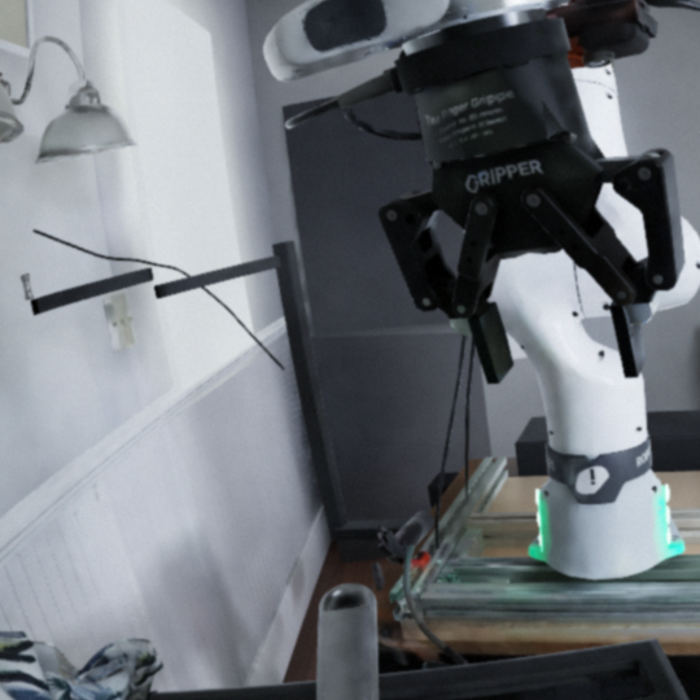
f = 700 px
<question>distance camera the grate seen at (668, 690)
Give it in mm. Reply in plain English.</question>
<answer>It's roughly 345 mm from the lens.</answer>
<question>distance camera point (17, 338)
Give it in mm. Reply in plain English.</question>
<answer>It's roughly 1123 mm from the lens.</answer>
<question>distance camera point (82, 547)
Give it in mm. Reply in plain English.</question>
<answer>It's roughly 1178 mm from the lens.</answer>
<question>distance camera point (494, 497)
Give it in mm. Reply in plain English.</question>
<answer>It's roughly 1124 mm from the lens.</answer>
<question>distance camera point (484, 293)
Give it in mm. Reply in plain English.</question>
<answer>It's roughly 359 mm from the lens.</answer>
